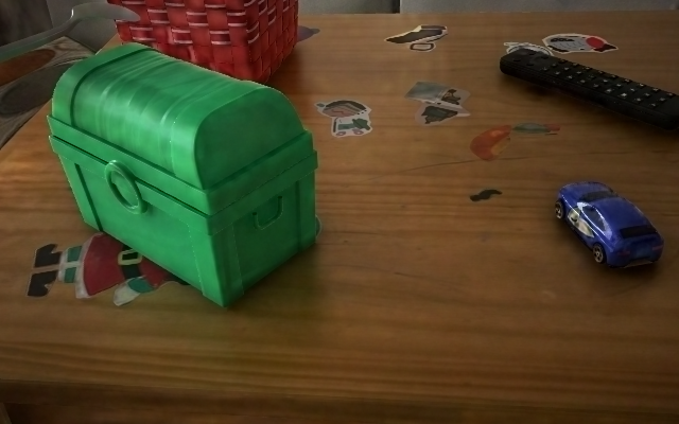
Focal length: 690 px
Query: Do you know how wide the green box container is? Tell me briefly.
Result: That'd be about 162 mm.
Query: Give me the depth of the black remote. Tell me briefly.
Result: Its depth is about 511 mm.
